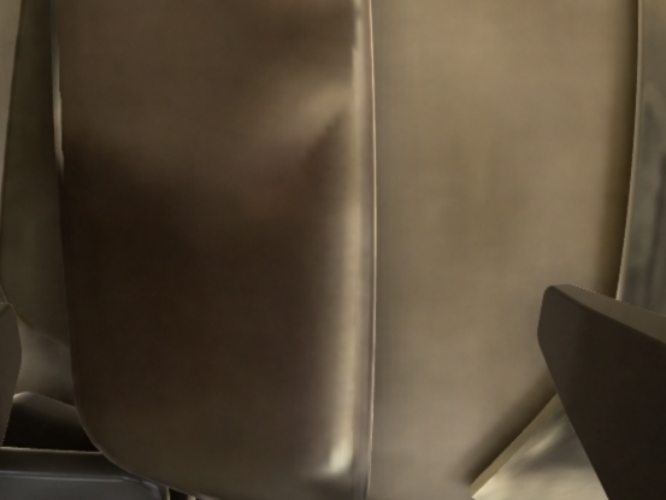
Operator: How far does the camera sit from pixel (1, 388)? Round it. Write numbers in words.
Robot: nine centimetres
Operator: Checking: how far is pixel (107, 399) from my camera right now? Round it. Write numbers in words.
Robot: eleven centimetres
Operator: Find the distance between pixel (293, 101) and pixel (158, 405). Round it. Write numbers in words.
Robot: five centimetres
Operator: Give me the range from the camera to pixel (263, 322). Round it. Write numbers in words.
Robot: eleven centimetres
